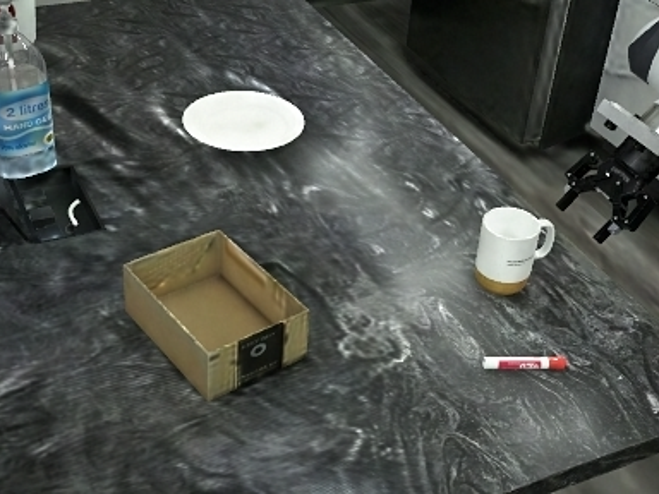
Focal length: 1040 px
Tell me whether the white mug seen at [495, 275] is closer to the camera than the spot at [174, 455]. Write 1 for yes and 0 for no.
0
Which is further into the scene, the brown cardboard box seen at [189, 318] or the white plate seen at [242, 114]?
white plate
Find the depth of the hand sanitizer bottle seen at [14, 83]. Report lengths in meters. Number only.
1.70
which one is more distant the spot at [143, 234] or the spot at [249, 2]
spot at [249, 2]
